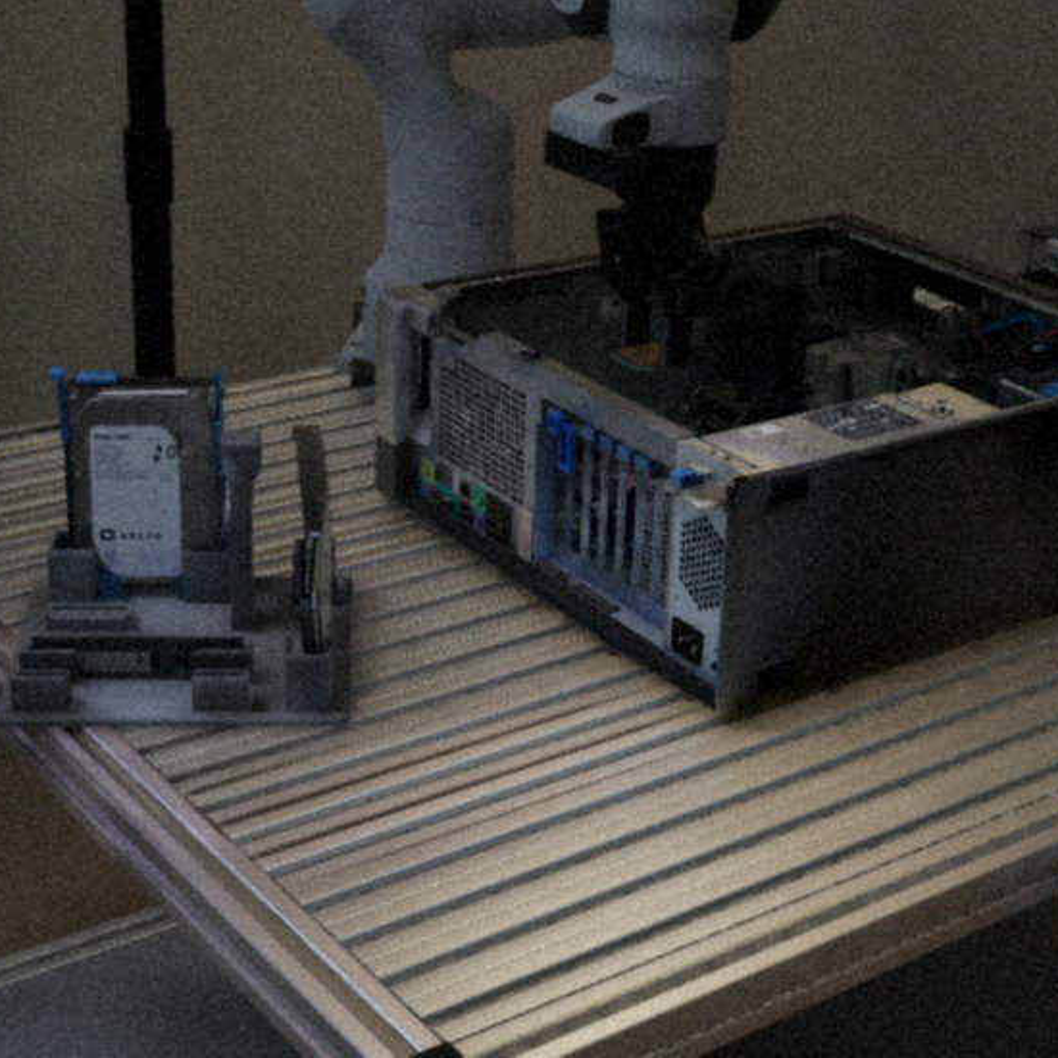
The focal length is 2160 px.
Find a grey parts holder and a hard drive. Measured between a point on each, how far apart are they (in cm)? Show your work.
Grey parts holder: pixel (37, 678), depth ≈ 133.4 cm
Hard drive: pixel (120, 489), depth ≈ 145.8 cm
Offset across the image ≈ 12.0 cm
Depth offset = 145.8 - 133.4 = 12.4 cm
Distance = √(offset across the image² + depth offset²) = √(12.0² + 12.4²) = 17.3 cm
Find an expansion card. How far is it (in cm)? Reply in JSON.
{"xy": [310, 601], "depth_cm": 133.9}
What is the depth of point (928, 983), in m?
1.99
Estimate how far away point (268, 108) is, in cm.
247.9
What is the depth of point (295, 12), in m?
2.46
